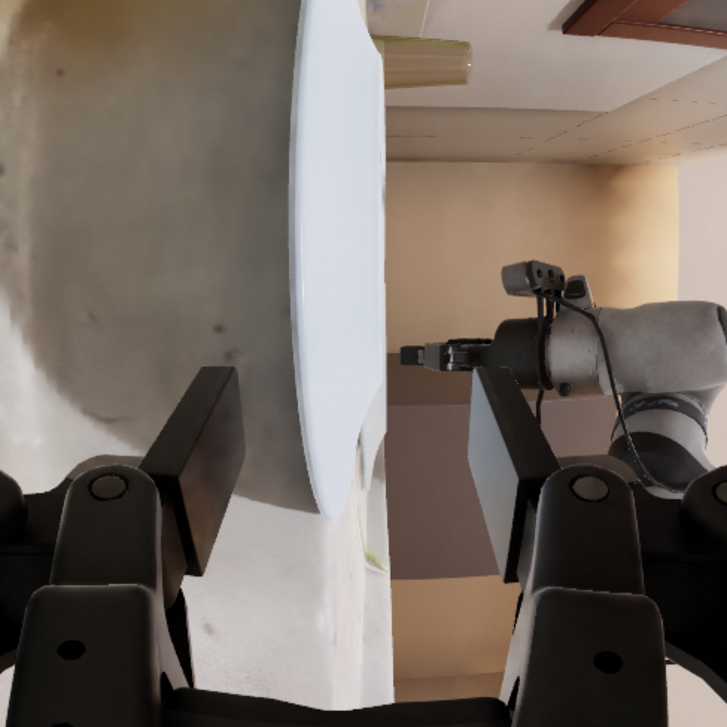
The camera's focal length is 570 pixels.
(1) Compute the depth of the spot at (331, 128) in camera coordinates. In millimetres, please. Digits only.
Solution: 139
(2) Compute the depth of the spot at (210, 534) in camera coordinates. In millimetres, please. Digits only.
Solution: 92
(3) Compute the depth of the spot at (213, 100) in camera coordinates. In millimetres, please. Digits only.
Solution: 173
